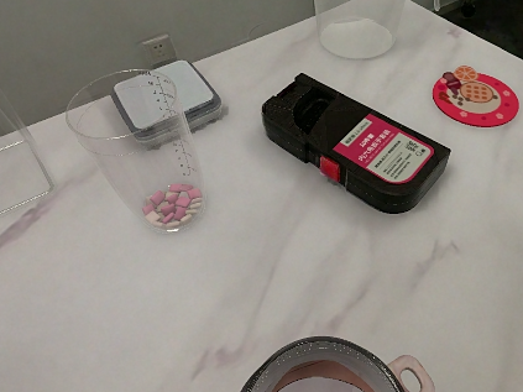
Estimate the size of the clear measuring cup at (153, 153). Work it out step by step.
Real size ~ 16.1 cm
Edge pixels: (102, 76), (197, 220)
Size in pixels = sqrt((197 - 102)**2 + (220 - 76)**2) = 173 px
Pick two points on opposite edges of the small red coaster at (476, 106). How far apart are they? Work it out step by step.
Real size ~ 11.3 cm
Edge pixels: (436, 82), (514, 116)
Size in pixels = sqrt((514 - 436)**2 + (116 - 82)**2) = 85 px
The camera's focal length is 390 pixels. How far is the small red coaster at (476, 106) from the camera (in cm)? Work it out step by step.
Distance = focal length * real size / size in pixels = 390 * 11.3 / 85 = 51.8 cm
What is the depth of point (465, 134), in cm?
50.0
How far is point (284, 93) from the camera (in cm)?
49.9
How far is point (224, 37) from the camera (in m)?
1.414
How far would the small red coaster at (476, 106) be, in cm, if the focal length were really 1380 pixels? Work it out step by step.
Distance = focal length * real size / size in pixels = 1380 * 11.3 / 85 = 183.5 cm
